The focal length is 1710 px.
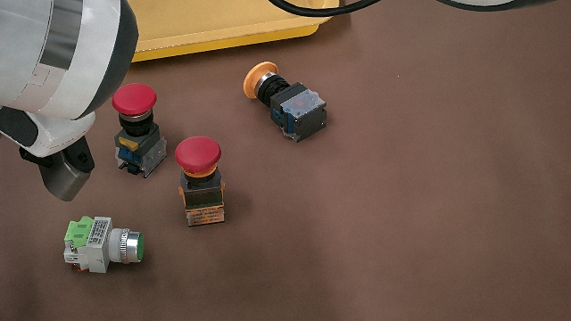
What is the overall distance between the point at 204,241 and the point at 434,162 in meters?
0.22

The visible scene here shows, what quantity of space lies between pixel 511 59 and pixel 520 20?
0.06m

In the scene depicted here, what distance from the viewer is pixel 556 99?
1561mm

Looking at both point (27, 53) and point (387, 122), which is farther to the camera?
point (387, 122)

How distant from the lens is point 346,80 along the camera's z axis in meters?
1.60

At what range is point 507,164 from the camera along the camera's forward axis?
4.916 feet

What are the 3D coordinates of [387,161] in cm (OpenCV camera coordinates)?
(9.0, 0.1, 150.9)

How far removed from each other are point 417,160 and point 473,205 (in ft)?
0.24

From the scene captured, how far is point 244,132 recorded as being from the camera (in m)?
1.55

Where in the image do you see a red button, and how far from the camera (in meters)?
(203, 176), 1.424 meters

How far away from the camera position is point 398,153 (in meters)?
1.52

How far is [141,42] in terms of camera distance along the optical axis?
5.260 ft

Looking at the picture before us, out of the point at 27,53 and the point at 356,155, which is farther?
the point at 356,155

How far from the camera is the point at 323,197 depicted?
4.854 feet

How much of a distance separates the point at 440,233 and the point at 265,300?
0.16m

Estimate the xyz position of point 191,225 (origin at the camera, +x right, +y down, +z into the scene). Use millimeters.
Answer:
(-80, 55, 1459)

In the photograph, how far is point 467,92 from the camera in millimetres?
1575

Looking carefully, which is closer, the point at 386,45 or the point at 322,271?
the point at 322,271

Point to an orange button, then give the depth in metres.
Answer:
(266, 82), 1.550 metres

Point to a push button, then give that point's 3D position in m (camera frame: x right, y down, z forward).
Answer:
(103, 245), at (-0.150, 0.070, 1.409)
